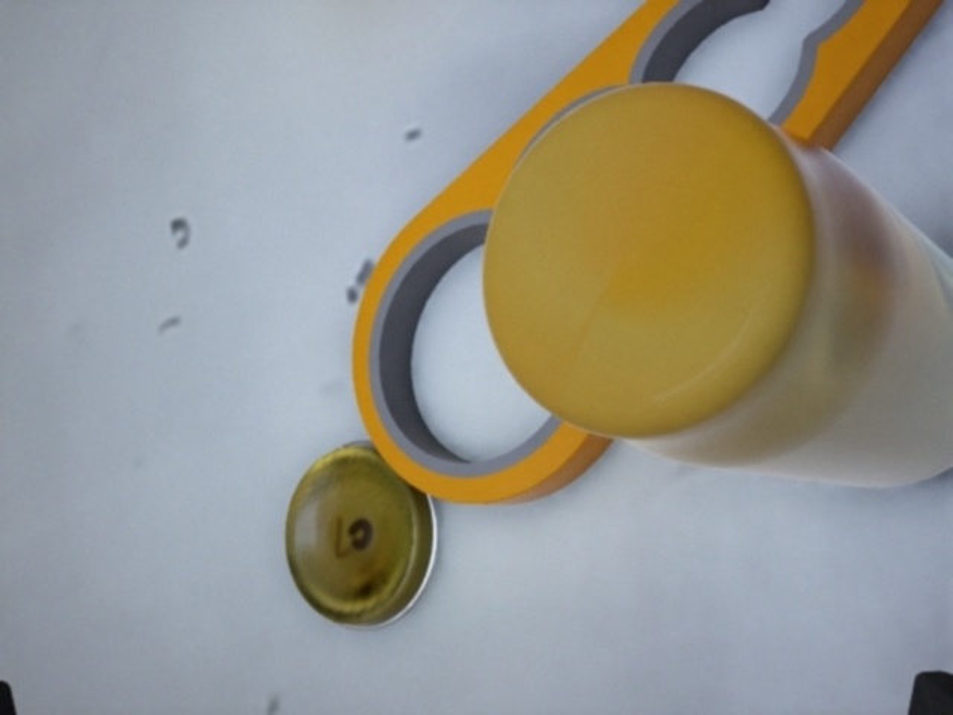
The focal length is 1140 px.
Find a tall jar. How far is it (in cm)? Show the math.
Location: (660, 212)
Opposite edges: (704, 467), (748, 107)
Apparent size = √((748 − 704)² + (467 − 107)²) = 363 px
Physical size ≈ 5.5 cm
Depth = focal length × physical size ÷ apparent size = 1140 × 5.5 ÷ 363 = 17.3 cm
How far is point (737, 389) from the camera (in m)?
0.152
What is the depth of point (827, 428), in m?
0.177
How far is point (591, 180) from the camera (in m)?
0.165
